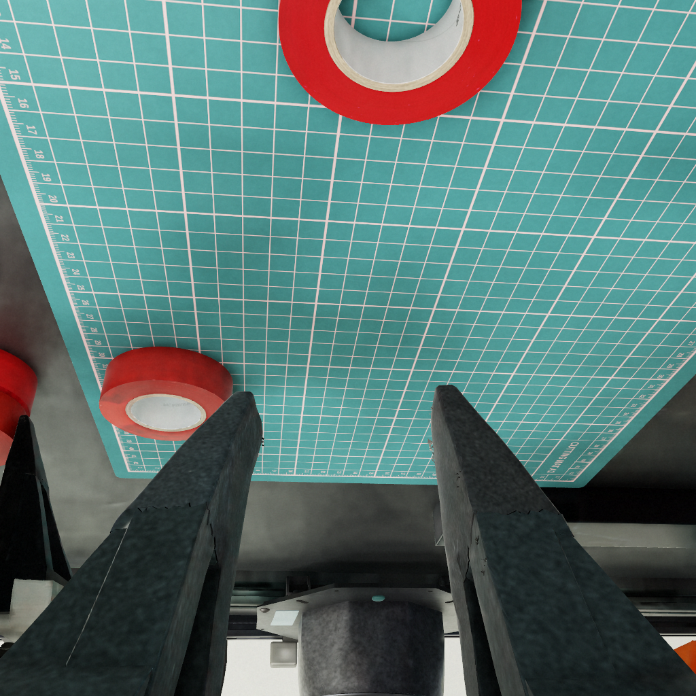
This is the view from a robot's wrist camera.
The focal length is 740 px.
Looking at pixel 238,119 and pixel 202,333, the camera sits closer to pixel 238,119.
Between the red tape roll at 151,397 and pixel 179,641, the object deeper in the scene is the red tape roll at 151,397.
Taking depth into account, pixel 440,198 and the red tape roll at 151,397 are 0.184 metres apart.
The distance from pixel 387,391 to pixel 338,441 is 0.062 metres.
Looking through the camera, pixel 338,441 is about 0.417 metres away.
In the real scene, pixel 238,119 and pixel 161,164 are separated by 0.032 metres, point to point.
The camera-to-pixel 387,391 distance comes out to 0.370 metres.
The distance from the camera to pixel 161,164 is 0.240 metres.
